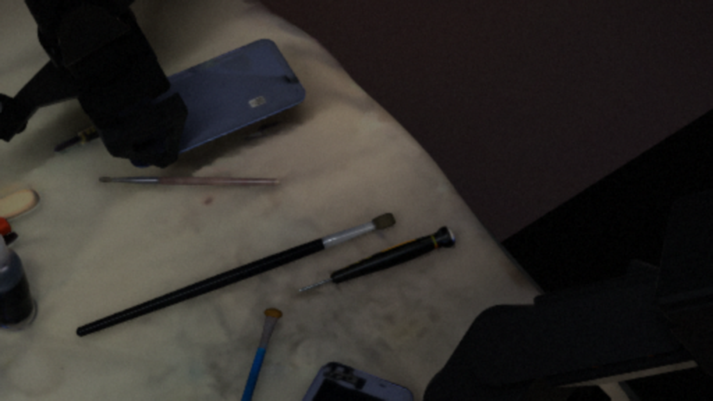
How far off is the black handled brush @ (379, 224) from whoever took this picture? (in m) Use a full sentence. In camera coordinates, the black handled brush @ (379, 224) has a depth of 1.88 meters.
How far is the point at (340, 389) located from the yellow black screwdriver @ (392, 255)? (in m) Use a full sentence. In the real scene, the point at (340, 389) and the yellow black screwdriver @ (392, 255) are separated by 0.12 meters, point to point.
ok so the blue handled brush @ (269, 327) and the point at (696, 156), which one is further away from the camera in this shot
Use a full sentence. Between the point at (696, 156) and the blue handled brush @ (269, 327), the one that lies farther from the camera is the point at (696, 156).
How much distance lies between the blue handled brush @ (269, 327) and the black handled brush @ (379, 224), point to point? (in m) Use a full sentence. The Euclidean distance from the blue handled brush @ (269, 327) to the black handled brush @ (379, 224) measures 0.13 meters.
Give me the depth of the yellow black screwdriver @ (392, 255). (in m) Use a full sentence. From the viewpoint of this photo, the yellow black screwdriver @ (392, 255) is 1.85 meters away.
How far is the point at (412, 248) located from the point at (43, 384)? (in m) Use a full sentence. The real-world distance between the point at (412, 248) and the point at (43, 384) is approximately 0.31 meters.
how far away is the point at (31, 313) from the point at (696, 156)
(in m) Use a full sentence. A string stretched from the point at (696, 156) to the point at (31, 313) would measure 0.93 meters.
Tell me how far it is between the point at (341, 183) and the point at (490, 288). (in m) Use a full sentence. The vector from the point at (341, 183) to the point at (490, 288) has a length of 0.16 meters.
